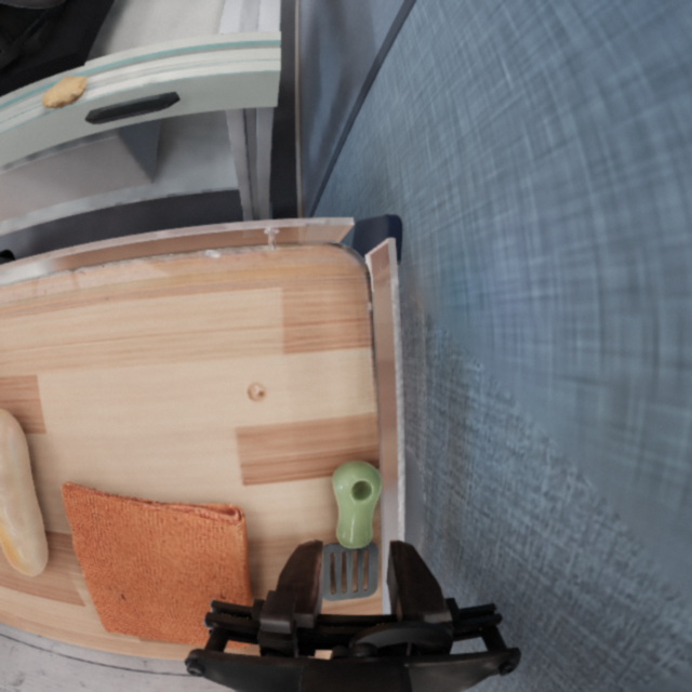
<question>In this image, is the orange cloth near x=133, y=542 over 30 cm away from the camera? (Y/N)</question>
<answer>N</answer>
<question>How far does the spot at x=131, y=199 lie from the point of view of this shot?</question>
<answer>42 cm</answer>
<question>Quick one: depth of the spot at x=132, y=34?</question>
<answer>16 cm</answer>
<question>Kindly provide the distance between the spot at x=42, y=559 and the orange cloth near x=133, y=542.</question>
<answer>7 cm</answer>
<question>How far back from the lens is the spot at x=349, y=481?</question>
<answer>14 cm</answer>
<question>If I'm looking through this camera, how far away is the spot at x=161, y=140?</question>
<answer>42 cm</answer>
